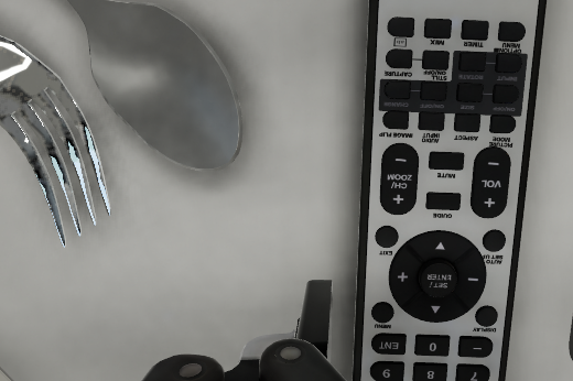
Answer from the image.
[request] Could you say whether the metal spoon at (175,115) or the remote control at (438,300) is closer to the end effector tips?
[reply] remote control
